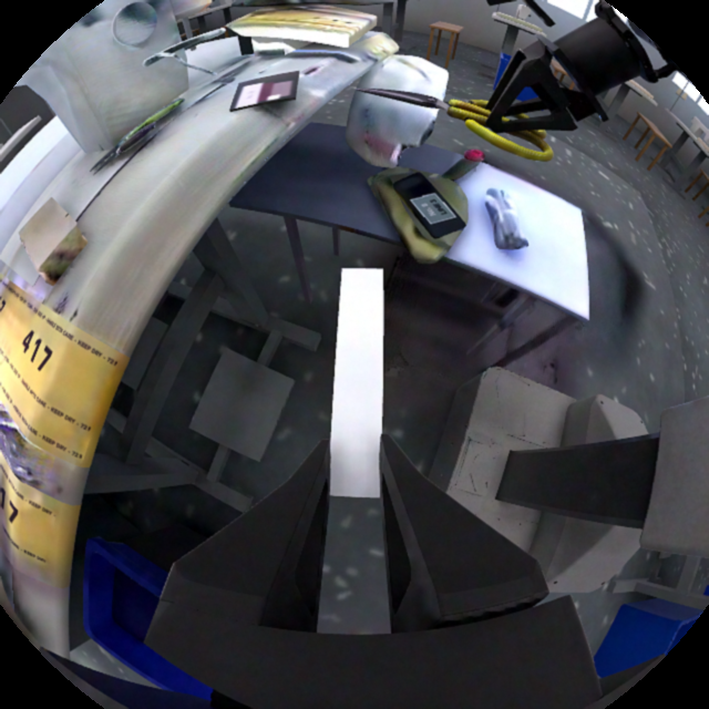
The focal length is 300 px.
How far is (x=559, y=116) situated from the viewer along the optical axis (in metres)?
0.141

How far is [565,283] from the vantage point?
1.484 feet

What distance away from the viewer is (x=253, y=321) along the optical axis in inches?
35.84

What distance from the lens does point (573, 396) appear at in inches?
35.29

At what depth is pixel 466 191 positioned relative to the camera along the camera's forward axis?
0.517 metres

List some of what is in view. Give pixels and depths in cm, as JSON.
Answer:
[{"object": "thread snips", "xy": [149, 125], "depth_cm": 17.9}, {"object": "yellow scissors", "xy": [476, 121], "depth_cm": 19.5}, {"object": "flat white strip", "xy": [346, 468], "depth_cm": 10.9}, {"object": "black phone", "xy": [413, 184], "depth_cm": 48.1}]

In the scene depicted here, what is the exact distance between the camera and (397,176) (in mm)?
494

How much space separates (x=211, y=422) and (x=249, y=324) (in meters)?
0.342

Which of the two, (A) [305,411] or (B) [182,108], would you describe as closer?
(B) [182,108]

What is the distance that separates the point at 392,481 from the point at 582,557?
66.3cm

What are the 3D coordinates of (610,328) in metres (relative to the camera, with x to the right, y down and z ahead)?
(1.154, -0.117, 0.993)

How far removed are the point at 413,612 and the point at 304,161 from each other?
688 millimetres

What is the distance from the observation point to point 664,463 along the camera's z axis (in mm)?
185

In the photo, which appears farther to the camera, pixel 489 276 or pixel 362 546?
pixel 362 546

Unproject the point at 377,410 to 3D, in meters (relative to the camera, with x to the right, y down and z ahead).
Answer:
(0.009, 0.022, 0.117)

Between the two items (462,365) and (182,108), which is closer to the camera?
(182,108)

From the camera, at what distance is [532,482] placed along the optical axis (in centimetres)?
47.0

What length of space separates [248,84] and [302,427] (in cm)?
82.2
